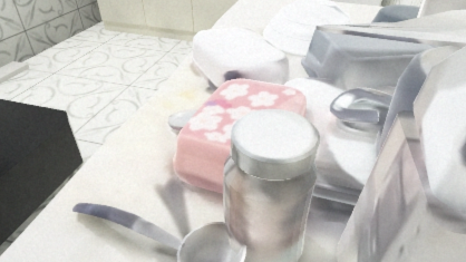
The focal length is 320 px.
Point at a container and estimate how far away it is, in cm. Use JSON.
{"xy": [245, 220], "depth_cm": 23.7}
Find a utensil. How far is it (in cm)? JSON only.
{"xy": [200, 241], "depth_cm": 27.2}
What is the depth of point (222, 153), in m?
0.325
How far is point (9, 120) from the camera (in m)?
1.216
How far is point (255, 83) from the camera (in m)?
0.447
